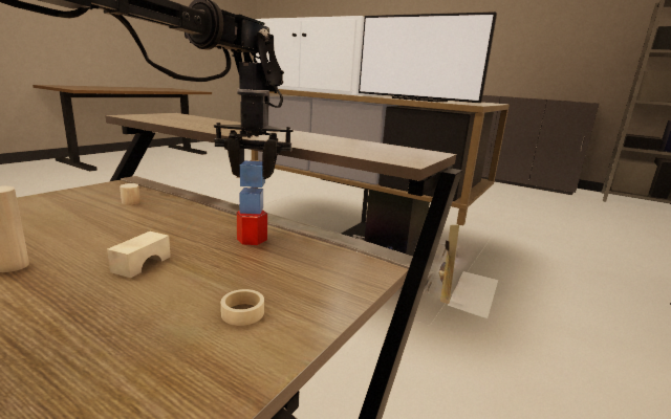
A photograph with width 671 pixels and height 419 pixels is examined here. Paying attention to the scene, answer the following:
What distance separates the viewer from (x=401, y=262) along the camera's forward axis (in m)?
0.504

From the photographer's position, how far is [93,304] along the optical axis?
0.380m

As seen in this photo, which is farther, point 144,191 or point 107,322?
point 144,191

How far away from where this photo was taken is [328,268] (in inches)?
19.02

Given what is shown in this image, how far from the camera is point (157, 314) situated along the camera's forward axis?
0.370m

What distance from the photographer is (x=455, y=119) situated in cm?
158.4

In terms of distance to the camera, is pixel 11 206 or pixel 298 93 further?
pixel 298 93

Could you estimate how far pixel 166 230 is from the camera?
56.4cm

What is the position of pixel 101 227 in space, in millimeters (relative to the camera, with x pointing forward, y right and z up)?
(560, -337, -26)

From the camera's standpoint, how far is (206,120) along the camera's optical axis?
2.529 feet

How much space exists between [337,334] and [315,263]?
0.481 feet

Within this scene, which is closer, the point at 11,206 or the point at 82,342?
the point at 82,342

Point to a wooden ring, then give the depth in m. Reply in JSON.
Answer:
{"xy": [249, 296], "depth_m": 0.392}

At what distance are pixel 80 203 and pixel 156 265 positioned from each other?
0.295 meters

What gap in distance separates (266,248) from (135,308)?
0.609ft

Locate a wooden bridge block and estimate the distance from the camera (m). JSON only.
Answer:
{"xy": [155, 246], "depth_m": 0.458}

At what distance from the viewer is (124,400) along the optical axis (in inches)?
10.72

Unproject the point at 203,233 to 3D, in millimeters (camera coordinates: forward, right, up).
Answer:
(566, -191, -34)

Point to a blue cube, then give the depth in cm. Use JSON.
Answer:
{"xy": [251, 177], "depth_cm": 51.4}

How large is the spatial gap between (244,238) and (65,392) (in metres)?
0.279
